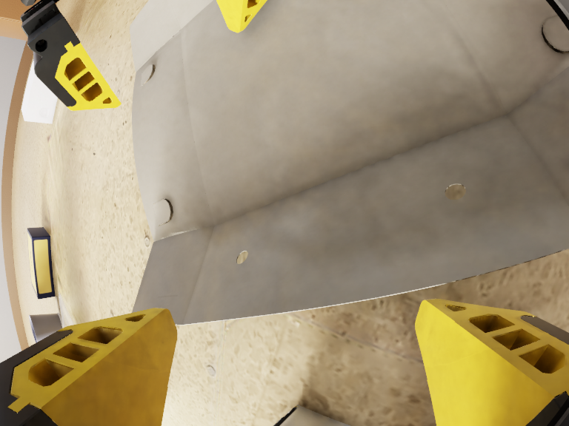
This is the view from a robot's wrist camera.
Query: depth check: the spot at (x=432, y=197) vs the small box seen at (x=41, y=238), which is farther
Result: The small box seen at (x=41, y=238)
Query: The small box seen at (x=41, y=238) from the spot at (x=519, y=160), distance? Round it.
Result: ~80 centimetres
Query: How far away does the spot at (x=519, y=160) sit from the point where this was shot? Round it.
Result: ~9 centimetres
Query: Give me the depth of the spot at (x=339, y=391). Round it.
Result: ~16 centimetres
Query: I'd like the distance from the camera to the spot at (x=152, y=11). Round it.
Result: ~25 centimetres
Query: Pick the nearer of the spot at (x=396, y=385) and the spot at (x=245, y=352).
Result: The spot at (x=396, y=385)
